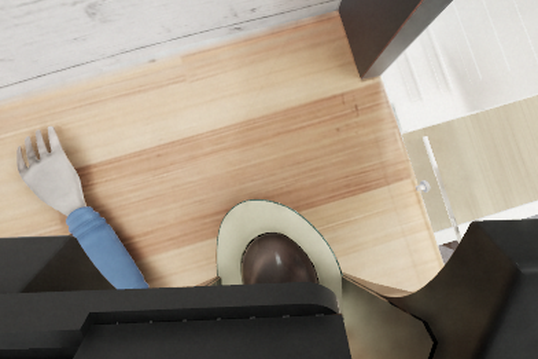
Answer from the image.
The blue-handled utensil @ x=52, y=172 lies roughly 13.4 cm from the fingertips.
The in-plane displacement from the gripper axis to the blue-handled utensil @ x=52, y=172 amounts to 12.1 cm left and 3.9 cm up.
